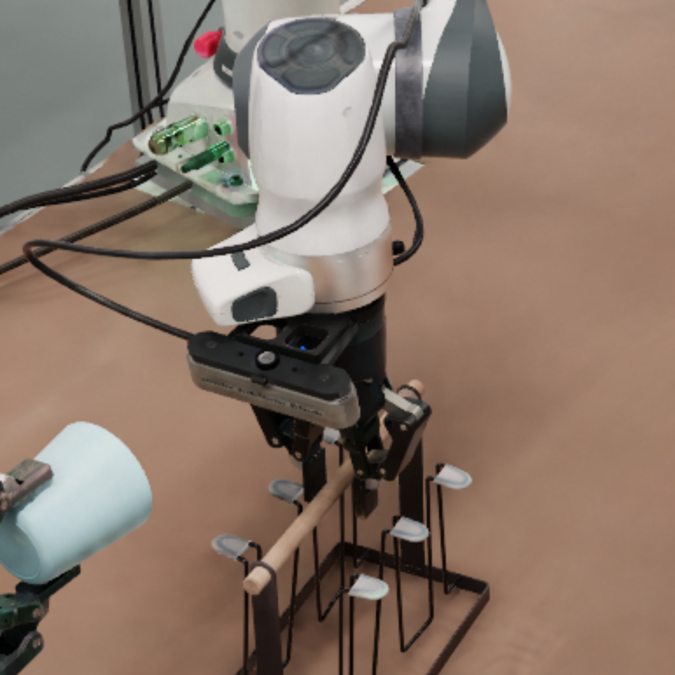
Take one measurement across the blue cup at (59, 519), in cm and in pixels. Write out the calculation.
Real size ≈ 10.3 cm
Endpoints: (7, 571), (129, 450)
Size in the image = √((129 − 7)² + (571 − 450)²) = 172 px
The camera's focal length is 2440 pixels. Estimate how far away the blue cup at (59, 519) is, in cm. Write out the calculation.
Distance from the camera = focal length × real size ÷ size in the image = 2440 × 10.3 ÷ 172 = 146.1 cm
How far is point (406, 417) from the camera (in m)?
1.637
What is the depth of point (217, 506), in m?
1.981
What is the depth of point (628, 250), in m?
2.262
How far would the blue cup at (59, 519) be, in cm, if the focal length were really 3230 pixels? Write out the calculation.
Distance from the camera = focal length × real size ÷ size in the image = 3230 × 10.3 ÷ 172 = 193.4 cm
